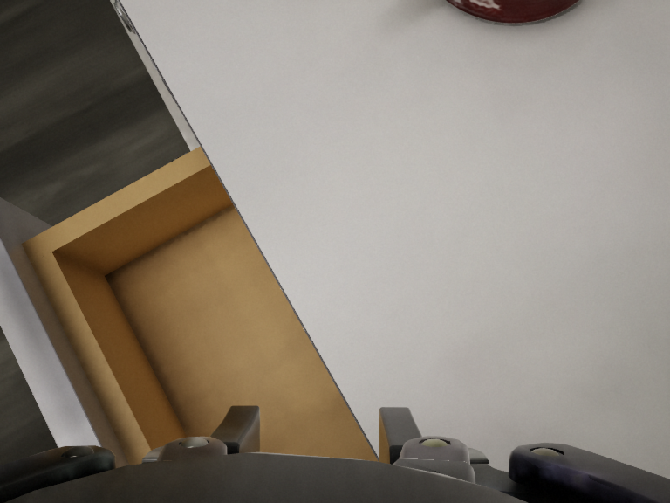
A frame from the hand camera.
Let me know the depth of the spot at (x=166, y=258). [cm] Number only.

45.4

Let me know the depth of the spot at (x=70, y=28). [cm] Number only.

126.1

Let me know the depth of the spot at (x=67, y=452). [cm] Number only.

11.5

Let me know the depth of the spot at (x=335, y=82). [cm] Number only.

30.8

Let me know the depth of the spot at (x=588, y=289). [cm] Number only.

28.8

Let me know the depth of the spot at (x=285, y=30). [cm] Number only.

31.4

